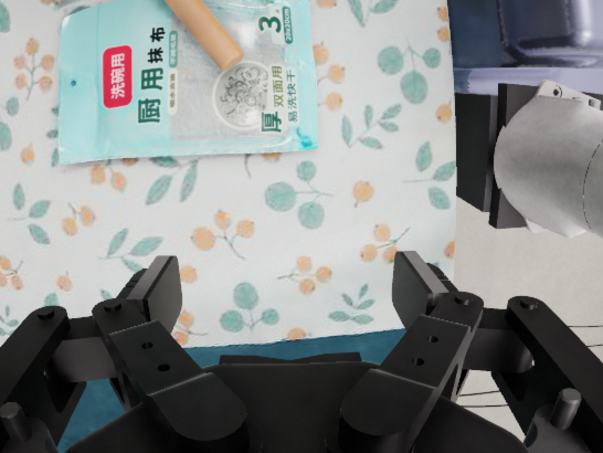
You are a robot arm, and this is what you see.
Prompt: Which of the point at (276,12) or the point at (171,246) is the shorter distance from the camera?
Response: point at (276,12)

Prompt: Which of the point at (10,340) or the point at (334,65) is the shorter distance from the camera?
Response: point at (10,340)

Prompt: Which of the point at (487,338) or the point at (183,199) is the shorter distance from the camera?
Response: point at (487,338)

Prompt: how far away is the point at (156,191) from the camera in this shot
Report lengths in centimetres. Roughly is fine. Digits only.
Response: 43

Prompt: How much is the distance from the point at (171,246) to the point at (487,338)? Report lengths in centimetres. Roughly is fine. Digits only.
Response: 40

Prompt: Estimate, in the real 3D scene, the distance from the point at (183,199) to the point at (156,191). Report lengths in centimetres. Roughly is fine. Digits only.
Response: 3

